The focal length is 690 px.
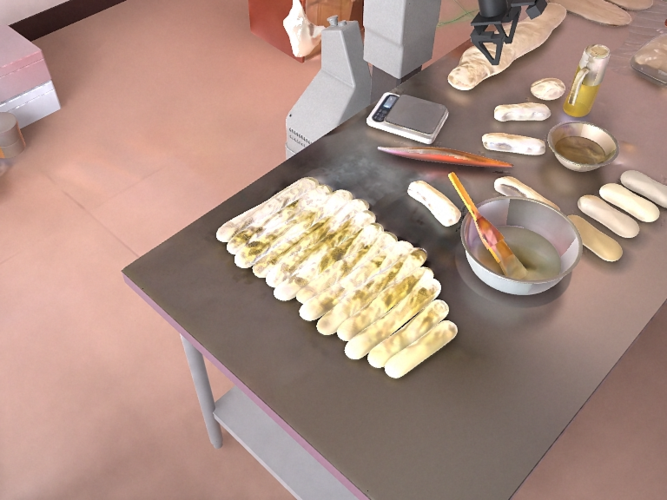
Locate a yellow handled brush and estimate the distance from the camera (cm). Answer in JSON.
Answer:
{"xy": [506, 264], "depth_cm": 136.4}

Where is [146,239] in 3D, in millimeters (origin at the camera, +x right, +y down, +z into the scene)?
(-689, -40, 2522)

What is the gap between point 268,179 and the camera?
157.4 centimetres

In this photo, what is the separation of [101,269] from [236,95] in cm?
109.6

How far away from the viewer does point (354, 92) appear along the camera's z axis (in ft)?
7.736

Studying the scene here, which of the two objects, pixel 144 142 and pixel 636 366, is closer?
pixel 636 366

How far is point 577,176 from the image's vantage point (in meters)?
1.588

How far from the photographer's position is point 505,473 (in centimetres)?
111.8

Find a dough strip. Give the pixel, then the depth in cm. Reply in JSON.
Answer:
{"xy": [307, 215], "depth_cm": 147.1}

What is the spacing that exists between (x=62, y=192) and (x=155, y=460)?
122.7 cm

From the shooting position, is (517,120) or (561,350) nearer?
(561,350)

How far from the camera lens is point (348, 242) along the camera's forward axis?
1.421 m

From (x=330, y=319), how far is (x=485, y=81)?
0.894 metres

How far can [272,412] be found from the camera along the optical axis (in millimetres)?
1203

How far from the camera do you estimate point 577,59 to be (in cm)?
190.3

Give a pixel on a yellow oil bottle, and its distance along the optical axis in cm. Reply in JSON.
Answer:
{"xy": [591, 78], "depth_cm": 164.1}

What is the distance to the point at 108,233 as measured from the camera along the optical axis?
8.326 feet

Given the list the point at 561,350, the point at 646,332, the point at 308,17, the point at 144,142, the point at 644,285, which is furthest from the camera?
the point at 308,17

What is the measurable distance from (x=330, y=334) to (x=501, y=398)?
1.084 ft

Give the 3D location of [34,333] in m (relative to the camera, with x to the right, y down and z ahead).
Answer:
(-0.980, 0.275, 2.245)
